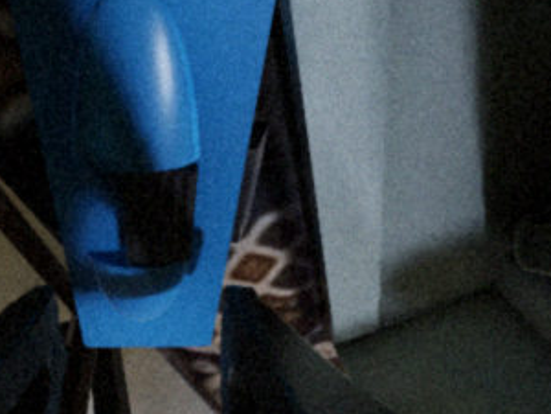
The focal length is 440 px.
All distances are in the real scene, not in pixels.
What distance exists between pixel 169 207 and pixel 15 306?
30 millimetres

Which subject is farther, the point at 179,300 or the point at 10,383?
the point at 179,300

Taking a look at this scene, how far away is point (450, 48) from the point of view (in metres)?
0.10

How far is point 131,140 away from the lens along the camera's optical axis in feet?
0.21

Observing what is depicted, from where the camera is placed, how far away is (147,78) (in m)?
0.06

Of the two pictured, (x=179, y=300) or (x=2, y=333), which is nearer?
(x=2, y=333)

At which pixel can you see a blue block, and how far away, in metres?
(149, 254), 0.081 metres

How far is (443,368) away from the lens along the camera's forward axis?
0.16 meters

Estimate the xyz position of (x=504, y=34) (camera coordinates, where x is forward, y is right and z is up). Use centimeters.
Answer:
(10.2, 4.0, 3.2)

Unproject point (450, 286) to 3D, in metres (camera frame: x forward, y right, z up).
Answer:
(0.167, 0.054, -0.028)

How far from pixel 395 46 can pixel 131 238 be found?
0.196 ft

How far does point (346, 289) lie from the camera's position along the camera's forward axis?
0.458 feet

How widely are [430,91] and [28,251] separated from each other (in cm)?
44.7

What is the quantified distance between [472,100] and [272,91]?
45mm

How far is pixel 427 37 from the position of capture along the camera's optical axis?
95 mm

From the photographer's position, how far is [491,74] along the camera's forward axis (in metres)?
0.11

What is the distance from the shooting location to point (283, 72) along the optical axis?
0.293 ft
